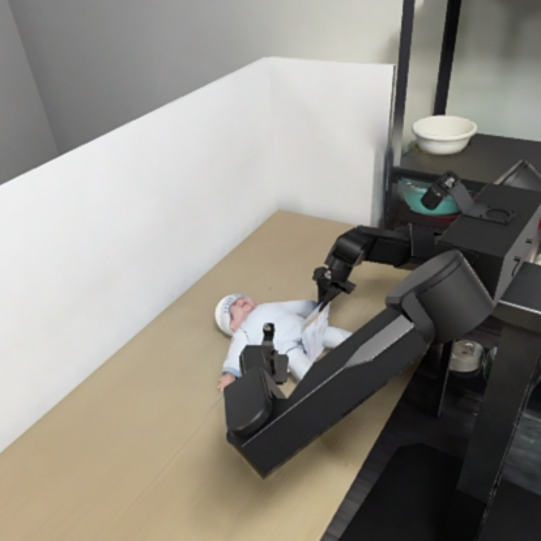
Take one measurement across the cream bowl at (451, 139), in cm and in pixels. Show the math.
Real size ≈ 18.9 cm
Edges: (415, 135), (473, 135)
Size in pixels = 473 - 415 = 58 px
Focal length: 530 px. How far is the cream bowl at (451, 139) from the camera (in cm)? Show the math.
Depth = focal length * real size / size in pixels = 530 * 18.9 / 58 = 172.7 cm
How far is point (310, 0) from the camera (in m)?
2.113
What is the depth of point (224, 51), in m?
2.470
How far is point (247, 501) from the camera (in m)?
1.157
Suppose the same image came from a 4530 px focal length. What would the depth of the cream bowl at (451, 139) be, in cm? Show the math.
Depth = focal length * real size / size in pixels = 4530 * 18.9 / 58 = 1476.2 cm
